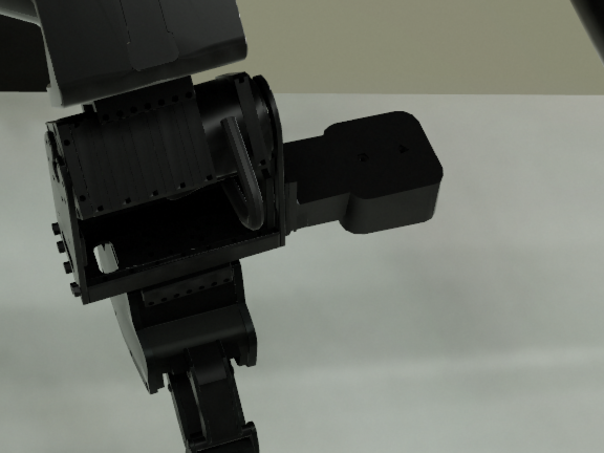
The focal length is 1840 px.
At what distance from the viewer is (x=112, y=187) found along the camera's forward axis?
76.8 cm

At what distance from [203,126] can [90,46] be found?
82mm

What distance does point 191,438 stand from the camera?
866 millimetres

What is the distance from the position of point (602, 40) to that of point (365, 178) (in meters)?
0.275

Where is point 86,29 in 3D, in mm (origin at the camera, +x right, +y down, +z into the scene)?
(-83, -76, 710)

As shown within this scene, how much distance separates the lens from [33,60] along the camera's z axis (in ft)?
4.185

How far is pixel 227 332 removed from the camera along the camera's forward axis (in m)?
0.859

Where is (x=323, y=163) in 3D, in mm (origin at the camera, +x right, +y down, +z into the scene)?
(10, -29, 849)

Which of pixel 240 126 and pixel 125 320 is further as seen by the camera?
pixel 125 320

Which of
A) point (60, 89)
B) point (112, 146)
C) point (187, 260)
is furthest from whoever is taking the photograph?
point (187, 260)

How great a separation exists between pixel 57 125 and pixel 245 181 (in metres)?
0.081

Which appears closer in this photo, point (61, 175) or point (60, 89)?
point (60, 89)

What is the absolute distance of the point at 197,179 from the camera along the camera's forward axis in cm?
77.6

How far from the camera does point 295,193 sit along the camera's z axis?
0.822 metres

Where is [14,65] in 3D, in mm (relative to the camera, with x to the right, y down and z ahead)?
(-199, -111, 1272)

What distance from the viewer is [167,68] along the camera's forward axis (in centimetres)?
71.7

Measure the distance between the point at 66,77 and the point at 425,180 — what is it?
20.4 cm

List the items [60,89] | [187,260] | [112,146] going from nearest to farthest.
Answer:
[60,89] < [112,146] < [187,260]

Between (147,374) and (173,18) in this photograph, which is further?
(147,374)

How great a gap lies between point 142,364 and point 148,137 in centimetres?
13.8

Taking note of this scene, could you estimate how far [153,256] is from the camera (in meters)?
0.842

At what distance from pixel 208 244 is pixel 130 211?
0.041 meters

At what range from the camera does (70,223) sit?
0.784m
